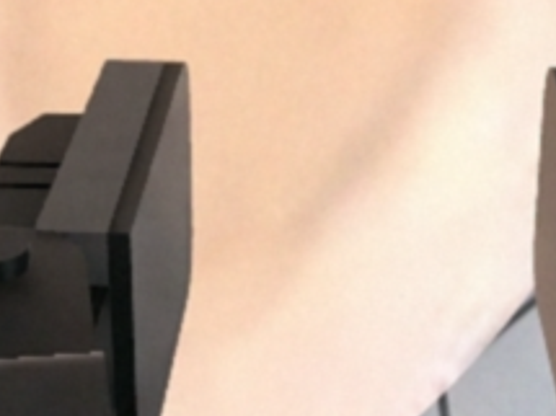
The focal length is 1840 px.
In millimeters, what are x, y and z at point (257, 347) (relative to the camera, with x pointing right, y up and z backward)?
(-3, -23, -306)

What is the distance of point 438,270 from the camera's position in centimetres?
33.4

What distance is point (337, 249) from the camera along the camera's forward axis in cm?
31.4

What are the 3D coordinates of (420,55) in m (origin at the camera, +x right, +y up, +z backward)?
(0.024, 0.026, -0.314)

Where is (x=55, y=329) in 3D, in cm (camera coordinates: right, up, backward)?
(-1.3, -0.7, -10.9)

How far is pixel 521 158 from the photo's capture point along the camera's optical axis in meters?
0.338

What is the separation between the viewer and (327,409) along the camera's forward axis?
0.322m

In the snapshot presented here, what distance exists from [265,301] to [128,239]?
0.595 ft

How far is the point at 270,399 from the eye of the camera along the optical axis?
1.020 feet

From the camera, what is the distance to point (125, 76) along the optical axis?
15.0cm

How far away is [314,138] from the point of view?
300 millimetres

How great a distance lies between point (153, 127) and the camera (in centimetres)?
14.0

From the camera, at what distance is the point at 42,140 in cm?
14.8
